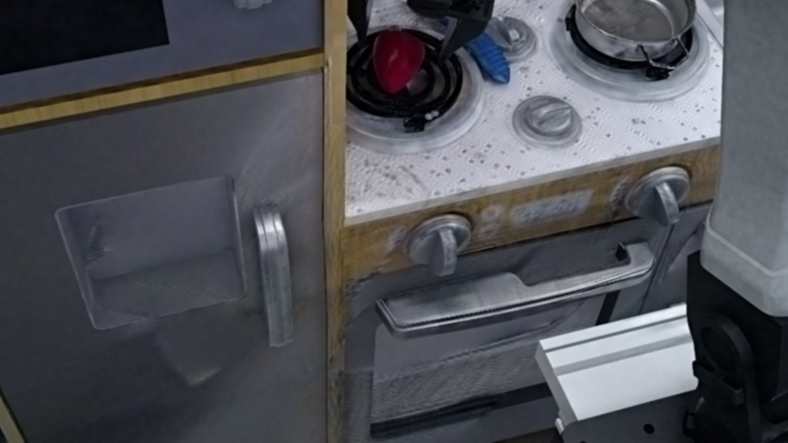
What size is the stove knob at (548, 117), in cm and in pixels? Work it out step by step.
Physical span ~ 3.6 cm
Edge pixels: (524, 117), (570, 117)
Apparent span = 570 - 524 = 46 px
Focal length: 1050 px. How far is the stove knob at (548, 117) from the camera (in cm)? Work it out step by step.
Depth = focal length * physical span / apparent span = 1050 * 3.6 / 46 = 82.2 cm
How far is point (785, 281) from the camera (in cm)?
46.8
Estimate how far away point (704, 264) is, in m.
0.511
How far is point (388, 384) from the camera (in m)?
1.046
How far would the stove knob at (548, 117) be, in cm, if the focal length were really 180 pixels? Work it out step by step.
Depth = focal length * physical span / apparent span = 180 * 3.6 / 46 = 14.1 cm
